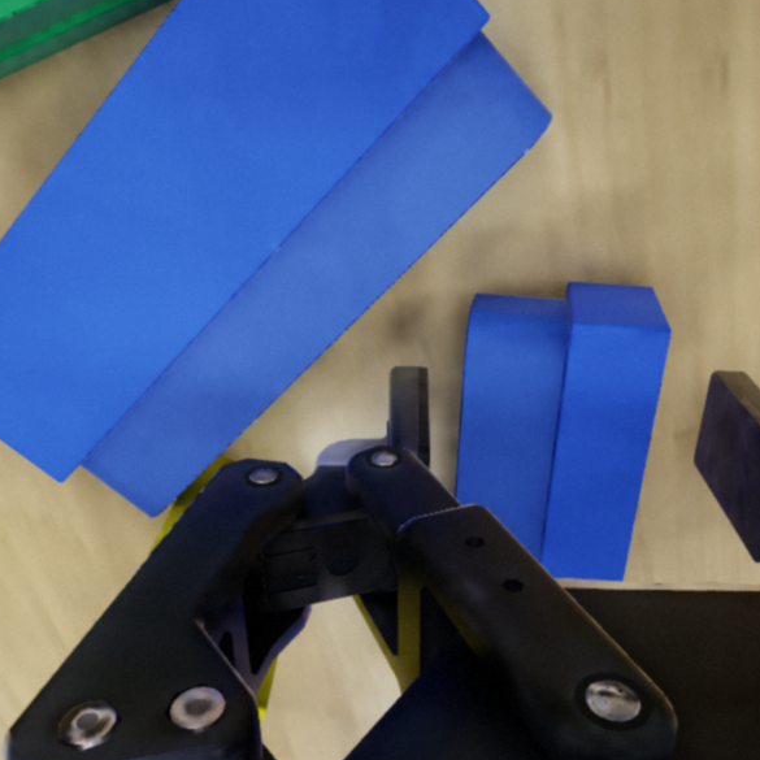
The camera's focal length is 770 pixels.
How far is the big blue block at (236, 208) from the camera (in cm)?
13.5
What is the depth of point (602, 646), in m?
0.077
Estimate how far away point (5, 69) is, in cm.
15.3
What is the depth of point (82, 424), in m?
0.162
